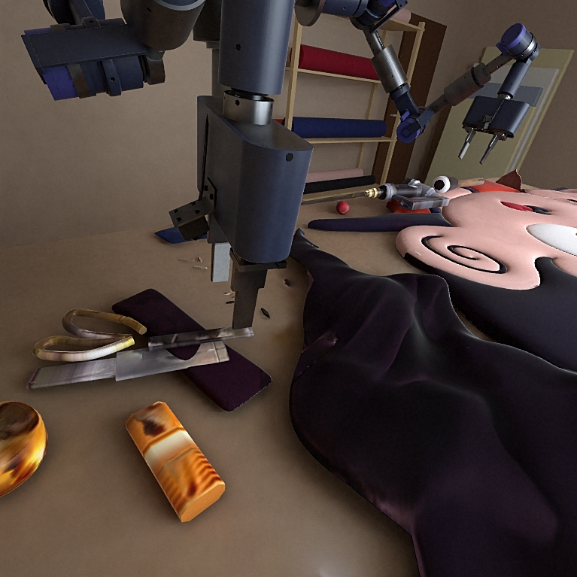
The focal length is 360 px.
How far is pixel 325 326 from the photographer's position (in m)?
0.439

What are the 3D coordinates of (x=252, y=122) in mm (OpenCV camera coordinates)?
(-26, -121, 258)

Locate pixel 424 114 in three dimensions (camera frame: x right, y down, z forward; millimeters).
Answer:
(463, -591, 1210)

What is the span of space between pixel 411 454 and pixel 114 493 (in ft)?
0.774

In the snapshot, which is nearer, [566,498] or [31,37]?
[566,498]

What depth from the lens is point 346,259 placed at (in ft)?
2.221

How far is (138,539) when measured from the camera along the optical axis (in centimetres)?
24.7

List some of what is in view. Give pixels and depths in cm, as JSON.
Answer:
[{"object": "orange patterned block", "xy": [156, 442], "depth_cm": 28.6}]

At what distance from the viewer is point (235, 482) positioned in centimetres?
28.8

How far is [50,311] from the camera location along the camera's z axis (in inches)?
17.55

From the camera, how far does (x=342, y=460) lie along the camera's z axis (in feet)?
0.945

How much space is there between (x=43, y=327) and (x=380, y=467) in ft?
1.307

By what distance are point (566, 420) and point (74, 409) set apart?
0.454 metres

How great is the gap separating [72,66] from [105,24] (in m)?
0.067

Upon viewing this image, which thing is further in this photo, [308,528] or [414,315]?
[414,315]

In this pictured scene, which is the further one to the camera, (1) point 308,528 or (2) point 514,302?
(2) point 514,302

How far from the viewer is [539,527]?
254 mm

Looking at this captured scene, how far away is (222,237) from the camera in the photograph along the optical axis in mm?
371
